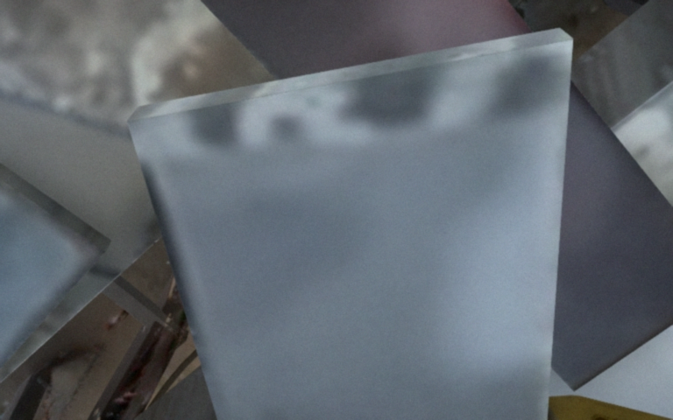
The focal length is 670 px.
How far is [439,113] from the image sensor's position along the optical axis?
2.56 inches

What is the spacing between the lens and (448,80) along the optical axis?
0.06m

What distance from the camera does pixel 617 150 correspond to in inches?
5.09

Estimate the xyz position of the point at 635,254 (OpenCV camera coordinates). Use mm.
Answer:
(62, 9, 140)

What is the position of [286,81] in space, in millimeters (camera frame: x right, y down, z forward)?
(-5, -13, 67)

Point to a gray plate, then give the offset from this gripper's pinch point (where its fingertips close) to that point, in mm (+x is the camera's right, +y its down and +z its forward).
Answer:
(444,173), offset (4, -35, -25)

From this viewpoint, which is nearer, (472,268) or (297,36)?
(472,268)

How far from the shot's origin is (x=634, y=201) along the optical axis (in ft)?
0.44

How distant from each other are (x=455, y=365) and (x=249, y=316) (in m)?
0.03

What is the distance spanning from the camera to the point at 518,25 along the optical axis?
0.12m

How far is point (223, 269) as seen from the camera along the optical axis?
0.242 ft

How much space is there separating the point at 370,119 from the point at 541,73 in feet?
0.06

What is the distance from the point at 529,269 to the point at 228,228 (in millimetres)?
33

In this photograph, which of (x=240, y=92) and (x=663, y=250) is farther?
(x=663, y=250)

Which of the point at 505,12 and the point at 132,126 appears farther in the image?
the point at 505,12

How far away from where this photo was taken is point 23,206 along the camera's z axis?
0.13m

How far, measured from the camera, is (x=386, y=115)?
65 millimetres

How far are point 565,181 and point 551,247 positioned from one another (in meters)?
0.06
